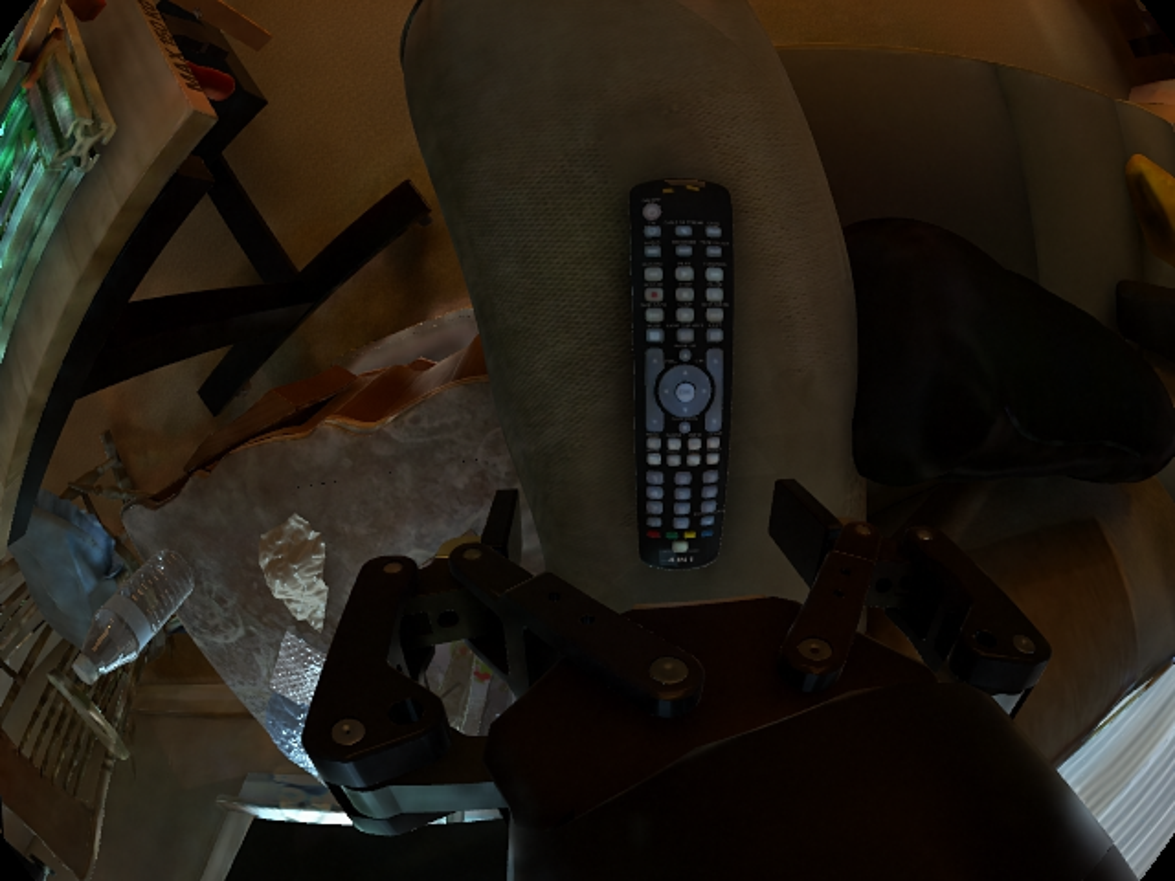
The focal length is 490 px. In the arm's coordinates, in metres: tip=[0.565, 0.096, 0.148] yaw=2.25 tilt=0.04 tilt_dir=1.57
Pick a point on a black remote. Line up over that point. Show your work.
Black remote: pixel (693, 454)
Spot straight below the gripper: (609, 416)
Offset right in the picture ≈ 0.037 m
Offset up in the picture ≈ -0.010 m
Picture right, in the arm's axes = (cos(yaw), sin(yaw)) = (cos(2.25), sin(2.25)) = (-0.628, 0.778)
Picture up, in the arm's axes = (-sin(yaw), cos(yaw)) = (-0.778, -0.628)
Move = offset right * picture right + offset up * picture up = 0.037 * (-0.628, 0.778) + (-0.010) * (-0.778, -0.628) = (-0.015, 0.035) m
New position = tip + move = (0.565, 0.096) + (-0.015, 0.035) = (0.550, 0.131) m
Length of the move = sqrt((-0.015)^2 + 0.035^2) = 0.038 m
Lined up before the move (within 0.02 m)? 0.038 >= 0.02, so no
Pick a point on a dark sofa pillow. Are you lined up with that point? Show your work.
Dark sofa pillow: pixel (1071, 406)
Spot straight below the gripper: (609, 416)
Offset right in the picture ≈ 0.350 m
Offset up in the picture ≈ 0.023 m
Picture right, in the arm's axes = (cos(yaw), sin(yaw)) = (cos(2.25), sin(2.25)) = (-0.628, 0.778)
Picture up, in the arm's axes = (-sin(yaw), cos(yaw)) = (-0.778, -0.628)
Move = offset right * picture right + offset up * picture up = 0.350 * (-0.628, 0.778) + 0.023 * (-0.778, -0.628) = (-0.238, 0.258) m
New position = tip + move = (0.565, 0.096) + (-0.238, 0.258) = (0.327, 0.354) m
Length of the move = sqrt((-0.238)^2 + 0.258^2) = 0.351 m
Lined up (within 0.02 m)? 0.351 >= 0.02, so no
